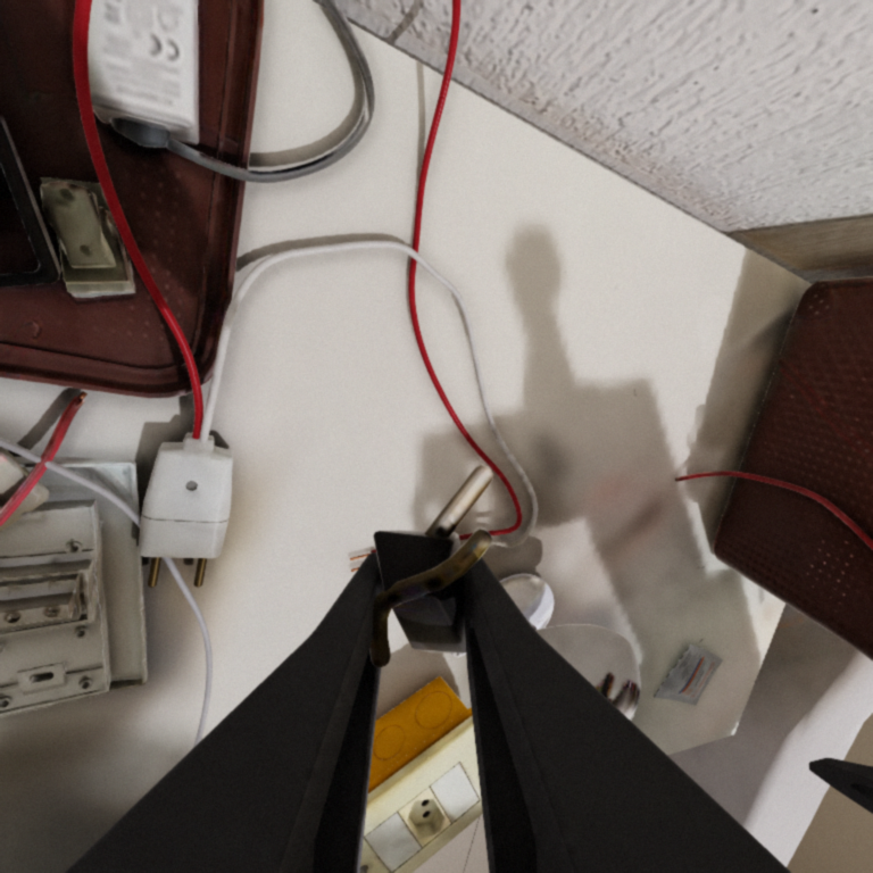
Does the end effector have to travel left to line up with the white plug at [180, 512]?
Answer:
yes
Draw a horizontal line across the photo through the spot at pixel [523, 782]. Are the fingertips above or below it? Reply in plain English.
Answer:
In the photo, the fingertips are above the spot at pixel [523, 782].
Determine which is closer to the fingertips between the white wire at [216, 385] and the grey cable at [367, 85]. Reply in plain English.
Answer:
The closer one is the white wire.
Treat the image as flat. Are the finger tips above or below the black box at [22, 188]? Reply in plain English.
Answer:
In the image, the finger tips are below the black box at [22, 188].
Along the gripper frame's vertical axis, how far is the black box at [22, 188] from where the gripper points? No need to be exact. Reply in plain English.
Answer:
It's 8 centimetres up.
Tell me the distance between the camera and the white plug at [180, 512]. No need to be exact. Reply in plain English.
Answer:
Roughly 20 centimetres.
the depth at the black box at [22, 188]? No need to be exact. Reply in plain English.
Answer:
13 centimetres, roughly.
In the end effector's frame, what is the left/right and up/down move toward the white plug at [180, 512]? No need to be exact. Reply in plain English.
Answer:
Go 11 centimetres left and 4 centimetres down.
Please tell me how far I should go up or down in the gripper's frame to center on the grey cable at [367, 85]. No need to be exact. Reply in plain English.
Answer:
Go 12 centimetres up.
